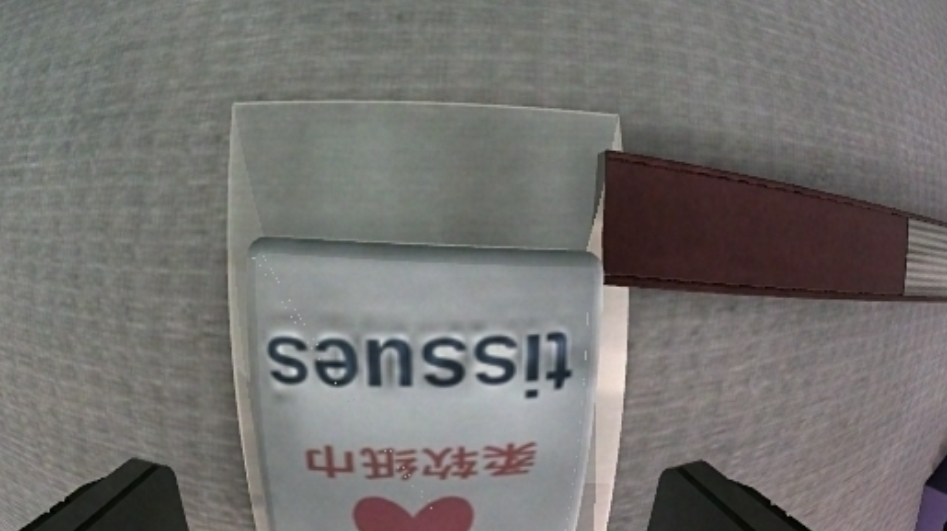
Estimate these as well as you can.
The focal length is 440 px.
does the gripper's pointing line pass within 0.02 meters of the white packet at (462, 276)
No
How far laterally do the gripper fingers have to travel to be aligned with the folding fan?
Right by 0.138 meters
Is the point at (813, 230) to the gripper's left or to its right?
Right
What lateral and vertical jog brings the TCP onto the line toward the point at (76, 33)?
Left by 0.112 meters / up by 0.114 meters
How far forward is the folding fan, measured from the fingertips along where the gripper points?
Approximately 0.021 meters
